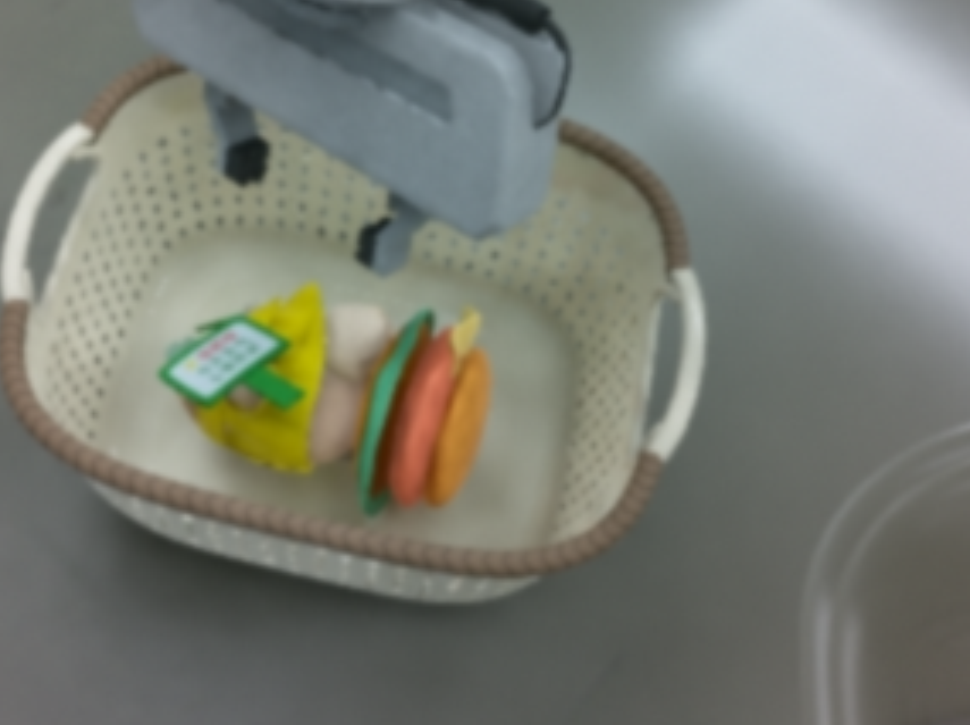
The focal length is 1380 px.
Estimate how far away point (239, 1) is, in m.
0.553
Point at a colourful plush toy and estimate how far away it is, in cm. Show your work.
Location: (304, 359)
Edge pixels: (156, 371), (486, 421)
Apparent size = sqrt((486 - 156)**2 + (421 - 371)**2) = 334 px
Real size ~ 15.0 cm
Distance = focal length * real size / apparent size = 1380 * 15.0 / 334 = 62.0 cm
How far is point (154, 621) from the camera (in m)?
0.691
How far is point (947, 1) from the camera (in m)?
0.909
